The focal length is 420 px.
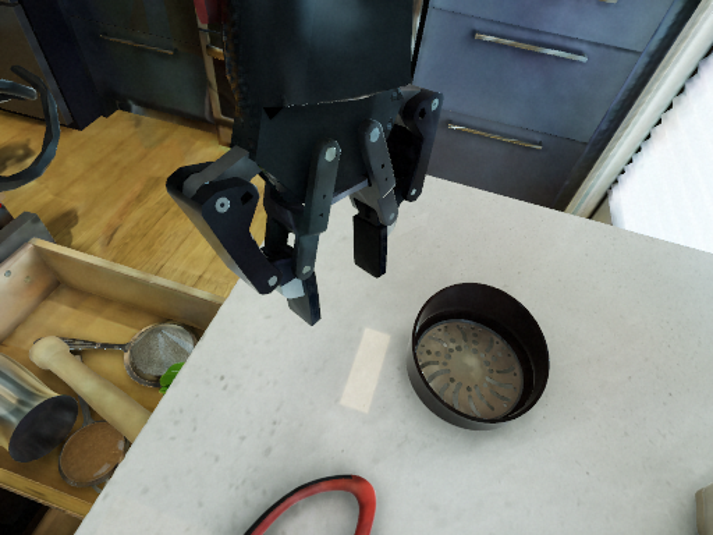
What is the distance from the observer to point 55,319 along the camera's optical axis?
1.993ft

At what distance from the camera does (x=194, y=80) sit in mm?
1679

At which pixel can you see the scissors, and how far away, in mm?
(354, 482), 212 mm

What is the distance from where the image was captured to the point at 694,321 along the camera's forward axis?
32.4 cm

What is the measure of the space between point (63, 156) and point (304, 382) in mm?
1966

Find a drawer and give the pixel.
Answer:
[527,67]

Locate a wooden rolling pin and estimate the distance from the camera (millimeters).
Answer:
(84, 379), 518 millimeters

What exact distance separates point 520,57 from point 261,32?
1428 mm

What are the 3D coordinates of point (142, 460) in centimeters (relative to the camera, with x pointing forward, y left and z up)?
(22.2, 11.3, -10.2)

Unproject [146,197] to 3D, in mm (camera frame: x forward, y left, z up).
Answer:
(1642, 815, 274)

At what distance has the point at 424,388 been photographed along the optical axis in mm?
243

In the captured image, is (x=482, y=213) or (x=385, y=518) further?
(x=482, y=213)

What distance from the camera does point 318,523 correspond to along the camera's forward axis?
0.697 feet

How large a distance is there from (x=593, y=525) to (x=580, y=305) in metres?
0.152

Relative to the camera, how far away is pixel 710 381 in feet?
0.954

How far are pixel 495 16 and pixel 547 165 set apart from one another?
0.559 metres

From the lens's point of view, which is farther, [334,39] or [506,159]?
[506,159]

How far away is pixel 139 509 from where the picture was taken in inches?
8.21

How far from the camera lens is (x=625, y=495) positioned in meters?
0.237

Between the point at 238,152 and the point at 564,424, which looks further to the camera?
the point at 564,424
